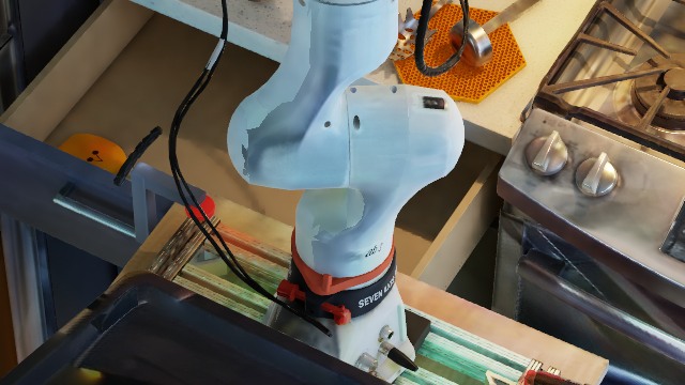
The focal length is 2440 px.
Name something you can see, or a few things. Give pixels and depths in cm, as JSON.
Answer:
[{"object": "range knob", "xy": [595, 174], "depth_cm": 304.4}]

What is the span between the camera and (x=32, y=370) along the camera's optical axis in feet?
8.724

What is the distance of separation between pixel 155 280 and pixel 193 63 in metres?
0.789

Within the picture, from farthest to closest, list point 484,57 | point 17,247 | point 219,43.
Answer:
point 17,247 → point 484,57 → point 219,43

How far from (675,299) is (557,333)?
1.006 feet

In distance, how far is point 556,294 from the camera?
3.164m

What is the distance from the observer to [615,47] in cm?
319.0

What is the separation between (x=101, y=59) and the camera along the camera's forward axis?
3.445 meters

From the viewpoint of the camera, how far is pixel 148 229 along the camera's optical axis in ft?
10.066

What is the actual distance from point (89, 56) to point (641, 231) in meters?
0.848

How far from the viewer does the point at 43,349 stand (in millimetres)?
2677

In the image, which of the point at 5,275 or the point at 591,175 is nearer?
the point at 591,175

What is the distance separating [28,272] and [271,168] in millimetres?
1144

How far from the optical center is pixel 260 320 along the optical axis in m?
2.919

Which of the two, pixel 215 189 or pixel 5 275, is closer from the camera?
pixel 215 189

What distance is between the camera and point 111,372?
2693mm

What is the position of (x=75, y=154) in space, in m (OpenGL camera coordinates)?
(-0.368, 0.052, -3.359)

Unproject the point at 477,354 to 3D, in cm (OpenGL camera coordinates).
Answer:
(16.0, -19.2, -288.8)
